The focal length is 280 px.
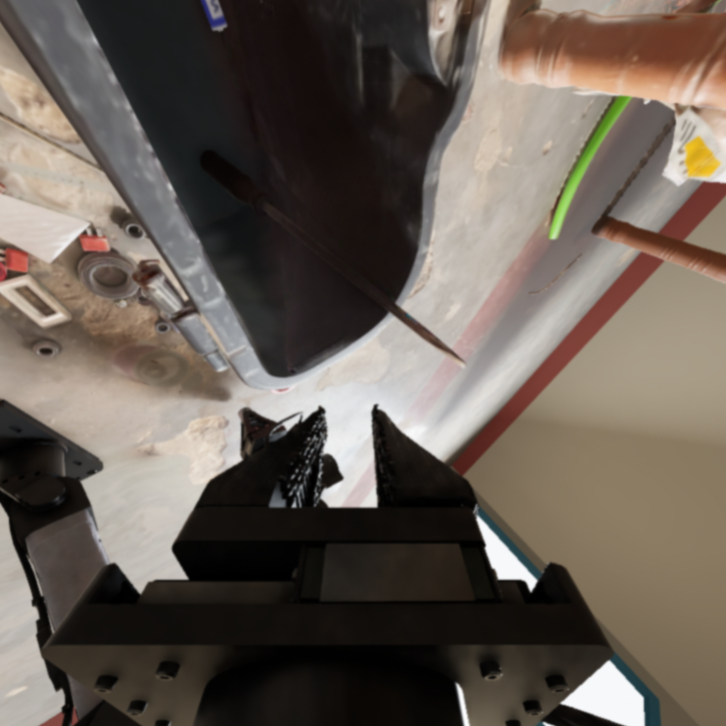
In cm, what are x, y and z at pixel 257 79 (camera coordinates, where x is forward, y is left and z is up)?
(29.2, 10.6, 28.3)

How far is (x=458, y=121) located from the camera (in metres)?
0.18

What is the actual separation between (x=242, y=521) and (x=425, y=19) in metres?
0.23

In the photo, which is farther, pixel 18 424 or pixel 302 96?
pixel 18 424

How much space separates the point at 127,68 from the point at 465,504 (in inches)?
17.17

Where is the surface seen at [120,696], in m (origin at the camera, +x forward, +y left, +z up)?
(0.060, 0.053, -0.073)

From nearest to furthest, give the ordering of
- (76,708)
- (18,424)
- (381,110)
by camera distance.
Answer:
(381,110), (76,708), (18,424)

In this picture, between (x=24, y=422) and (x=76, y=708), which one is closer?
(x=76, y=708)

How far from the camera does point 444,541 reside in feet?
0.20

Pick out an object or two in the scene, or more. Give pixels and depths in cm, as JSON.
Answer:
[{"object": "large dark ring", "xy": [112, 257], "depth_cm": 33.2}, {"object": "blue battery", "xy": [211, 1], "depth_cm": 26.3}, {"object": "green hose", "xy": [575, 173], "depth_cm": 84.2}, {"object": "screwdriver", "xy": [236, 180], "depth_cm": 30.5}]

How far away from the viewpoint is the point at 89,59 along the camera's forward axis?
0.289 ft

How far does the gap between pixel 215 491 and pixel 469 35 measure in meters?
0.24

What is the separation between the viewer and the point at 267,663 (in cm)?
4.9

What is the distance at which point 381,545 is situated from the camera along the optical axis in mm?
61

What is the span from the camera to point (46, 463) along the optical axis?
380 millimetres

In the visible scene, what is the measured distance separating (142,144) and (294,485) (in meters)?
0.13

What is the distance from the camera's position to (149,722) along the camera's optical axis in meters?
0.07

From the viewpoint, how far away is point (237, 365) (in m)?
0.19
